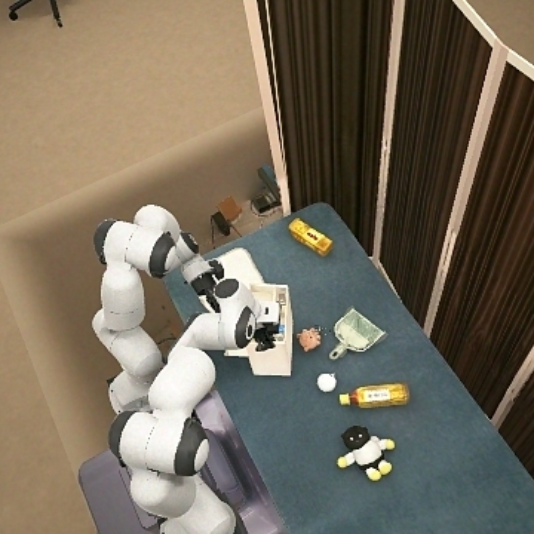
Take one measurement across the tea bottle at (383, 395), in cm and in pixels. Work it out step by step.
Real size ≈ 18.9 cm
Endpoints: (348, 398), (409, 393)
Apparent size = sqrt((409 - 348)^2 + (398 - 393)^2) = 61 px
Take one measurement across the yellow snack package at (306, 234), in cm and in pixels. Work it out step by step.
Real size ≈ 18.6 cm
Endpoints: (290, 224), (330, 250)
Apparent size = sqrt((330 - 290)^2 + (250 - 224)^2) = 48 px
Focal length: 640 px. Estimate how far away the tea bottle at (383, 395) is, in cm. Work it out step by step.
Distance = focal length * real size / apparent size = 640 * 18.9 / 61 = 198.3 cm
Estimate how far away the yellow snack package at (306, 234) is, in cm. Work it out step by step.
Distance = focal length * real size / apparent size = 640 * 18.6 / 48 = 248.0 cm
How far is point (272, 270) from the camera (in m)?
2.35
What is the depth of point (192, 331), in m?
1.64
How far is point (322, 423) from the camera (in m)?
2.03
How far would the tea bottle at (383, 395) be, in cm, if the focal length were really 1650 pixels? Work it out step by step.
Distance = focal length * real size / apparent size = 1650 * 18.9 / 61 = 511.2 cm
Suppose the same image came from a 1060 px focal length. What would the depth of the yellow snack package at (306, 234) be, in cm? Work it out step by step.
Distance = focal length * real size / apparent size = 1060 * 18.6 / 48 = 410.8 cm
